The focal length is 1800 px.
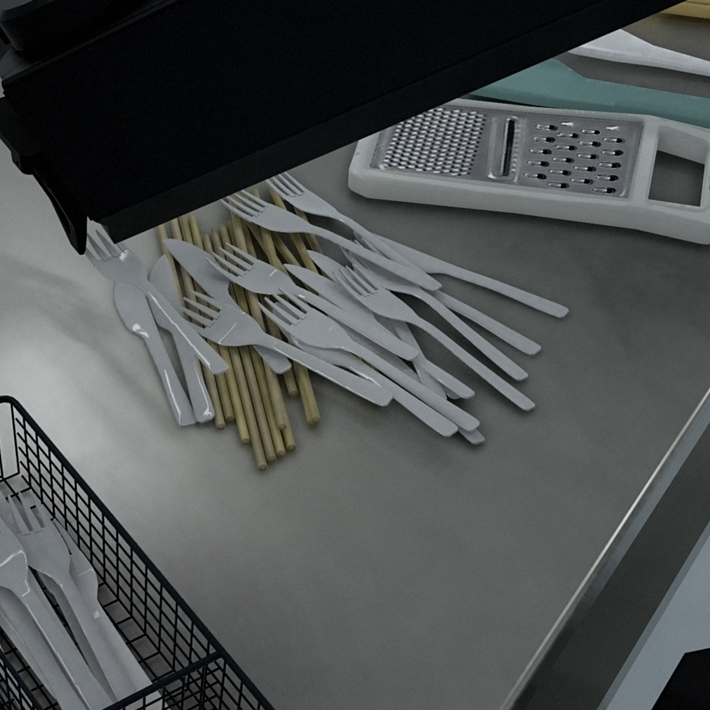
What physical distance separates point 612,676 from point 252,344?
68.5 centimetres

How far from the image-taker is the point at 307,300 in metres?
1.111

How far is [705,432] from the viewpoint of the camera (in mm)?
1876

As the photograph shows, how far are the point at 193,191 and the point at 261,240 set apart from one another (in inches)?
18.64

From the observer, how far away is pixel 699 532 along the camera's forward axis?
1.768 metres

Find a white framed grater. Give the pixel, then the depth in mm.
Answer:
[526, 153], 1235 mm

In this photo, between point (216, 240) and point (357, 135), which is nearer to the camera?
point (357, 135)

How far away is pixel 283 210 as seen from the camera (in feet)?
3.896

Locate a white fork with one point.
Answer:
[135, 268]

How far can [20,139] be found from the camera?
1.031m

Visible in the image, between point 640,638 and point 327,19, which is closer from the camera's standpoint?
point 327,19

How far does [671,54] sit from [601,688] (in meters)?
0.595

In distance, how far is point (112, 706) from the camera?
827mm

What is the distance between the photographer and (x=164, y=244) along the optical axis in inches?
46.32

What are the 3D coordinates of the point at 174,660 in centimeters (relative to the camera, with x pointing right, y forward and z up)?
(-9.1, 90.8, -15.4)

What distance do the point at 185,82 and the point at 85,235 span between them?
1.461ft

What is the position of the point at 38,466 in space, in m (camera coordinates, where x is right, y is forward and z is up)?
(-0.173, 0.989, -0.061)

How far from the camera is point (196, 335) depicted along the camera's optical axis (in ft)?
3.432

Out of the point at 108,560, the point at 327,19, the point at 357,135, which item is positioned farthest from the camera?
the point at 108,560
